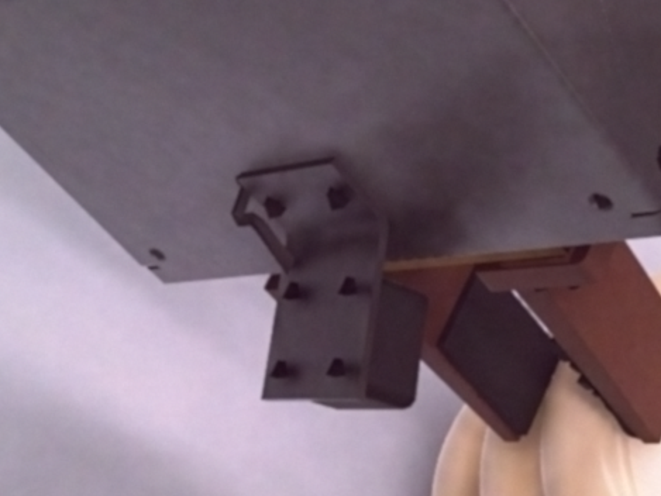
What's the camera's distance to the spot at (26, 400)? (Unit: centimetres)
43.3
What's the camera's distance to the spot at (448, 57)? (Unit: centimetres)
25.6
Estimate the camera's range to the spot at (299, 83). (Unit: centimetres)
28.0
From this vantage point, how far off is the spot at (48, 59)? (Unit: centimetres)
31.1
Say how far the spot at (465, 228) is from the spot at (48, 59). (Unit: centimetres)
9.0
